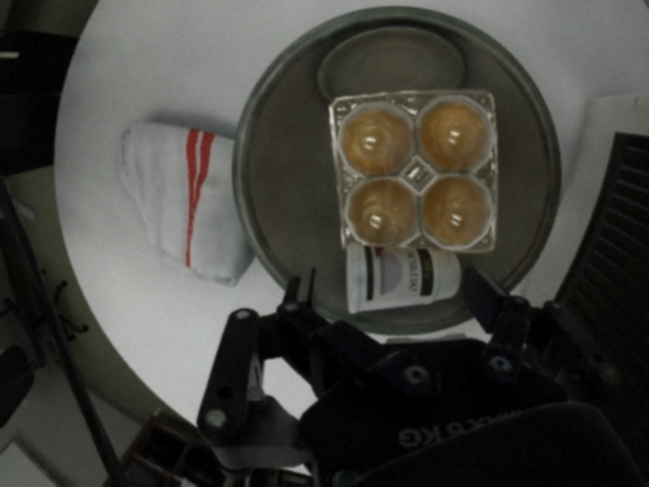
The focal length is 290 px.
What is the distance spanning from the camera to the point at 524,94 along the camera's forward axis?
12.1 cm

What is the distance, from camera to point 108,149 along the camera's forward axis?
0.26 metres

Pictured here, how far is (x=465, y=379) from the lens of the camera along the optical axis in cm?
7.3

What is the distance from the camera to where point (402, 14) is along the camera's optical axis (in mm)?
116

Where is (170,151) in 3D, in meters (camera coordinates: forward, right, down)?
(0.219, -0.134, -0.080)

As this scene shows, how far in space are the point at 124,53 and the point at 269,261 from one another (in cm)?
29.0

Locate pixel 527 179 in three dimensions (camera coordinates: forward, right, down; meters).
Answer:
(0.152, 0.132, -0.041)

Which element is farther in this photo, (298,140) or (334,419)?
(298,140)

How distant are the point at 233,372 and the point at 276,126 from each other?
0.15 meters

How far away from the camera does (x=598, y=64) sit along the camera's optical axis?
145mm

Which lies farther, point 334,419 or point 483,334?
point 483,334

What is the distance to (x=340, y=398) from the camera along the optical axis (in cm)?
6.9

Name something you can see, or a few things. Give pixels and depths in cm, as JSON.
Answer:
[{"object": "white container", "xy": [394, 275], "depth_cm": 15.8}]

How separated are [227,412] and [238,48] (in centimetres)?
26.0

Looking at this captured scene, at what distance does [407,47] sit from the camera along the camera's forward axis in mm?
134

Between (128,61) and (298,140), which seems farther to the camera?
(128,61)

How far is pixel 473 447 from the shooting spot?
3.2 cm

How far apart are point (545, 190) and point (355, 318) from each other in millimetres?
146
